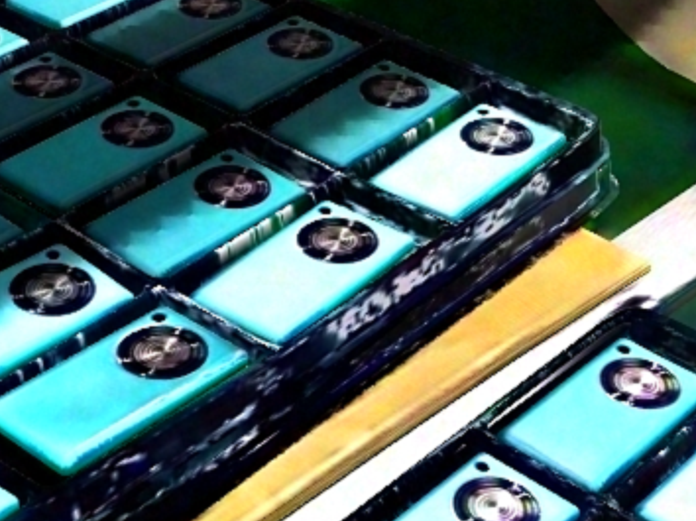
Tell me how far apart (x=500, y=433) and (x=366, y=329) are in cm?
8.0

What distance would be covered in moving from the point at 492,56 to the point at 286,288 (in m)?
0.40

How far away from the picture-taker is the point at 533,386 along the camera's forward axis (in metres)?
0.73

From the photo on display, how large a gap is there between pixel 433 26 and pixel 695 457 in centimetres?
46.4

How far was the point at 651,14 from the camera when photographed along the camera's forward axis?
1.08 metres

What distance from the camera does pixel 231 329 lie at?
2.183ft

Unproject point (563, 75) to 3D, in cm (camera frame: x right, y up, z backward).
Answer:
(14.1, 12.2, -102.8)

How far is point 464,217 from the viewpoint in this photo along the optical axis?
755 millimetres

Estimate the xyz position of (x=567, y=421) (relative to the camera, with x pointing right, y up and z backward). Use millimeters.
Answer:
(102, -75, -716)

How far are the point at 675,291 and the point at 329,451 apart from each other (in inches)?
8.98

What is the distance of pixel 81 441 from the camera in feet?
1.96

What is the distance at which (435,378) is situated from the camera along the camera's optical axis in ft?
2.39

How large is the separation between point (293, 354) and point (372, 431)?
62 mm

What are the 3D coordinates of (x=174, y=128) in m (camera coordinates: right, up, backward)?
(-0.092, 0.069, -0.803)

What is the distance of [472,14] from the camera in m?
1.10

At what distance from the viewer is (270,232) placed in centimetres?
73.8

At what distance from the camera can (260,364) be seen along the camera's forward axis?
64.5cm
